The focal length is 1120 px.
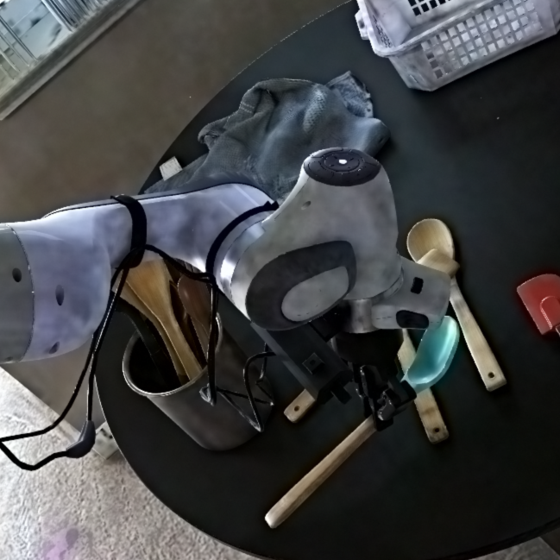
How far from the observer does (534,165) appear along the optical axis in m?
1.532

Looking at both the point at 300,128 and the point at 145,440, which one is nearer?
the point at 145,440

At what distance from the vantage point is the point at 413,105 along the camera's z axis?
1714mm

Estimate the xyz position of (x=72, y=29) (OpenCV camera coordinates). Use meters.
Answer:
(-0.375, -0.453, 2.062)

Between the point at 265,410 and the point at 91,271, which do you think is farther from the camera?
the point at 265,410

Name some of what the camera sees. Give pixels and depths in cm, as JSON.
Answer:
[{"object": "large red scraper", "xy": [542, 303], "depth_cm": 137.7}]

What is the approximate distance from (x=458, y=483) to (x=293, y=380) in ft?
0.977

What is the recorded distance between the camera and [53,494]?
8.667 ft

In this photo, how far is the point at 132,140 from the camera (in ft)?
7.392

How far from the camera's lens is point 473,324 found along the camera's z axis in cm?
141.0

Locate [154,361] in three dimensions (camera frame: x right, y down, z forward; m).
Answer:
(-0.164, 0.105, 1.459)

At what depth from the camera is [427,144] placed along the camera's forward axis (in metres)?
1.651

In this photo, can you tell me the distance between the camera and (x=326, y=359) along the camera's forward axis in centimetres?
107.4

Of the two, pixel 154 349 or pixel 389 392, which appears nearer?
pixel 389 392

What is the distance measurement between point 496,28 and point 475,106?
11.5 centimetres

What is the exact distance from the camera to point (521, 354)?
1361mm

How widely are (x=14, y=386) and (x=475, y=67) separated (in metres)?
1.695

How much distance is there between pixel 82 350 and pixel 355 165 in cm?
154.0
